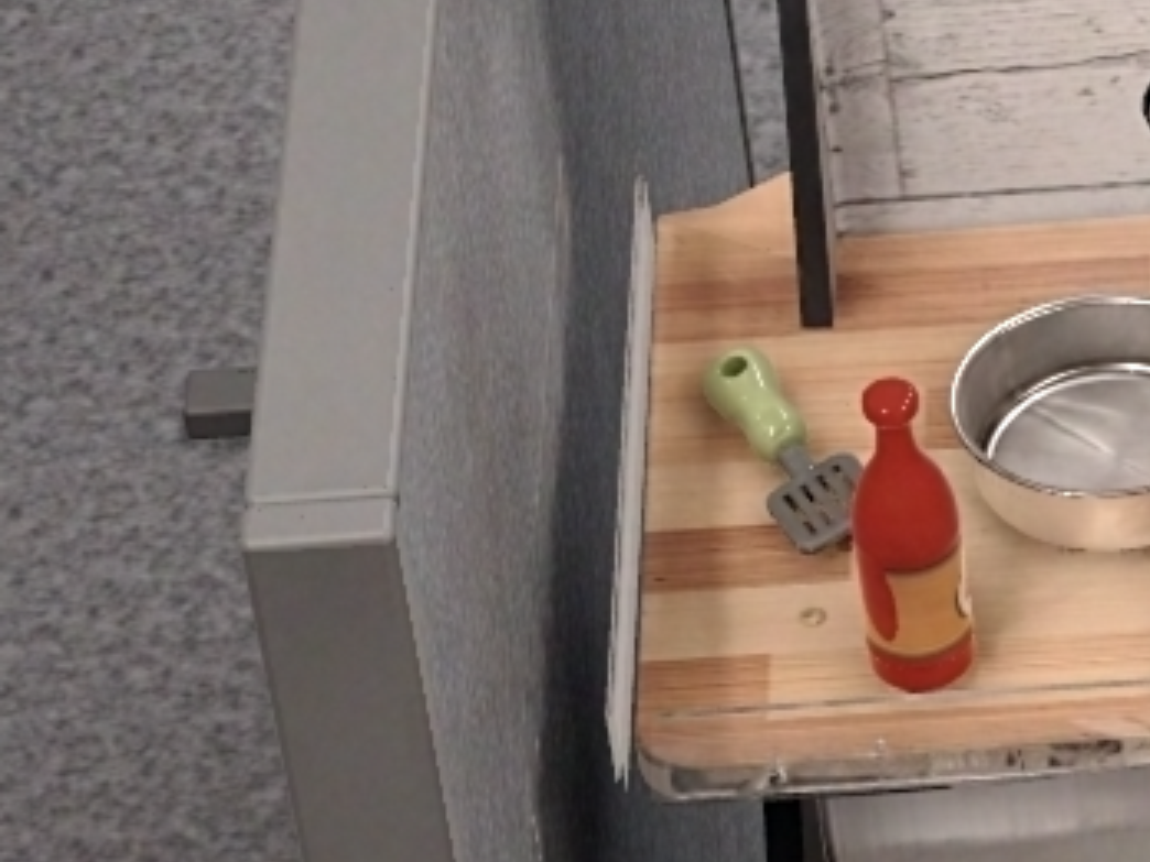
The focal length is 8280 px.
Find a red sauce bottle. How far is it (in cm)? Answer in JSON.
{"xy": [920, 520], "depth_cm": 253.4}
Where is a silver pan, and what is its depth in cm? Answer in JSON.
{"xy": [1108, 437], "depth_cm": 266.0}
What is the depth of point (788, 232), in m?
2.754
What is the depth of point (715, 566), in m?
2.632
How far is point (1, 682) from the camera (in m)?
3.515
